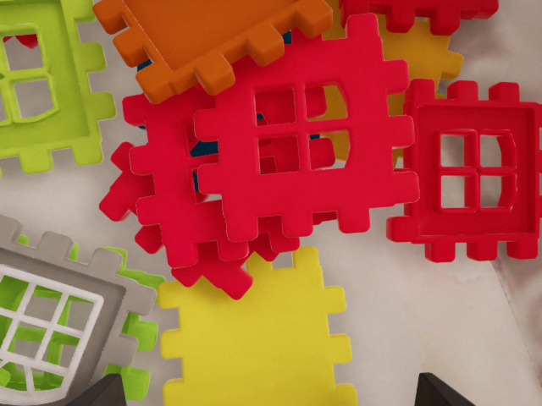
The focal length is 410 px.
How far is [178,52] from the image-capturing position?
0.335 feet

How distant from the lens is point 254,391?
4.60 inches

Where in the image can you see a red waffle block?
(374, 183)

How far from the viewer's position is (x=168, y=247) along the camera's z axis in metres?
0.110

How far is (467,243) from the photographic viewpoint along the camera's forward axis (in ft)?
0.422

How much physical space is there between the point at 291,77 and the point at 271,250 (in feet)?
0.153

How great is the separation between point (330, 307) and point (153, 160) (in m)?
0.066

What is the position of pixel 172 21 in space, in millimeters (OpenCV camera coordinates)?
(-26, -48, 107)

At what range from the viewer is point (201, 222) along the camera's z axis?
11.0 cm

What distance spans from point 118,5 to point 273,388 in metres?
0.113

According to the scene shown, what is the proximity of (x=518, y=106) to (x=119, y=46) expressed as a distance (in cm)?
11.8

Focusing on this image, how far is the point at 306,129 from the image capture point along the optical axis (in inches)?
4.06

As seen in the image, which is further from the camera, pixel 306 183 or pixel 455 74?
pixel 455 74

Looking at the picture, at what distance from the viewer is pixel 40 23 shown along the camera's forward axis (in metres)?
0.117

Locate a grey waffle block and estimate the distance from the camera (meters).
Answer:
[53,250], 0.112 meters

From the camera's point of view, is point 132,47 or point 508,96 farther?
point 508,96

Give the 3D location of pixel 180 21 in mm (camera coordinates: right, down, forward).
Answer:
(-24, -47, 106)

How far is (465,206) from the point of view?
5.05 inches
